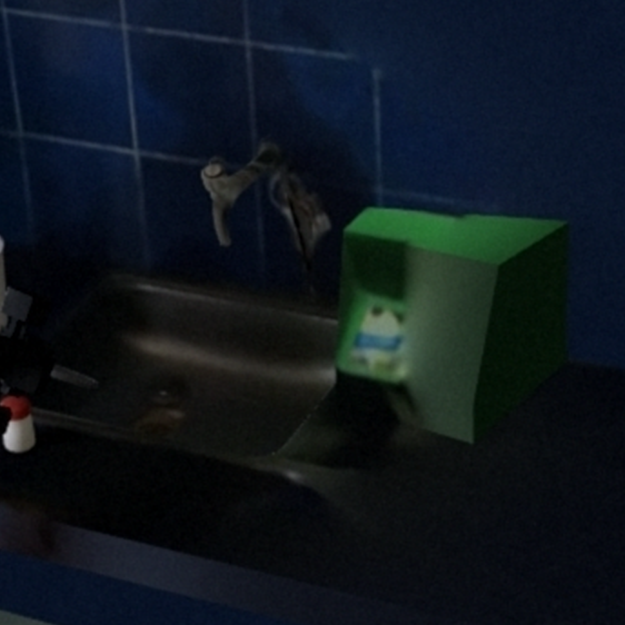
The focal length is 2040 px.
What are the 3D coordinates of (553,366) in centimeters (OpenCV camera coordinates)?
(34.4, 7.6, 290.3)

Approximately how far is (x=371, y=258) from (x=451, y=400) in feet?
0.738

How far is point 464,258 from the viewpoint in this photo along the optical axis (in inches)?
107.79

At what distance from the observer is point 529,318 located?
9.220 ft

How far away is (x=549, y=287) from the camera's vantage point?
283.0 cm

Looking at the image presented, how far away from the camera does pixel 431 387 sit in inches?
108.82

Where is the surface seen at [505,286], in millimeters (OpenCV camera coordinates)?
(261, -35, 2742)

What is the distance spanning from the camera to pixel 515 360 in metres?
2.801

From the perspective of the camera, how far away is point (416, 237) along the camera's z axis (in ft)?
9.153

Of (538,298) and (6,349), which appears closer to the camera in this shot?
(6,349)

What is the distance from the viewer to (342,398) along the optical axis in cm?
285.9

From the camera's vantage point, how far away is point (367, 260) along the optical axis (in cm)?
279.9

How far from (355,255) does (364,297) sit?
0.193 ft

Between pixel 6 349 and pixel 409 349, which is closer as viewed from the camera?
pixel 6 349

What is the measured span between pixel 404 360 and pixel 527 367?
18.4 cm

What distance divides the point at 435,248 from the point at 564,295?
223mm
